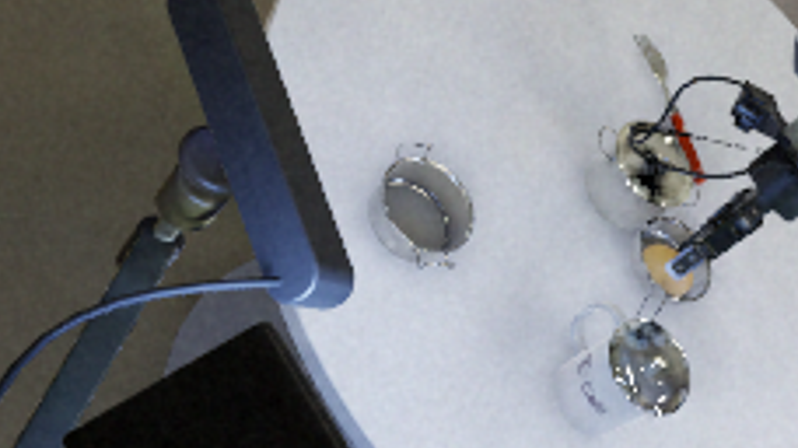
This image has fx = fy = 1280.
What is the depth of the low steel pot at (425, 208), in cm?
119.5
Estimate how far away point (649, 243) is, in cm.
138.2
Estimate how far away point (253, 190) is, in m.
0.595
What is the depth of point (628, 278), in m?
1.347
